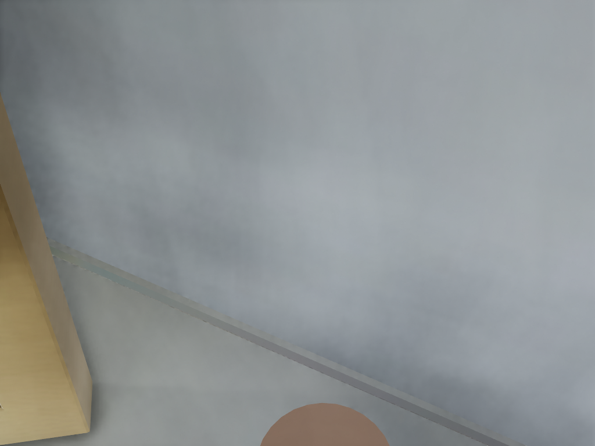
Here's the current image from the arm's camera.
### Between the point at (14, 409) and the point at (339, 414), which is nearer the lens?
point at (339, 414)

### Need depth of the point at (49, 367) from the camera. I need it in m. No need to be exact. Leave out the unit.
0.16

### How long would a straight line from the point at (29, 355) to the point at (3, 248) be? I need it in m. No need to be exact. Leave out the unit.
0.04

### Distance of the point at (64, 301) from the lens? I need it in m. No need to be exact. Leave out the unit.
0.17

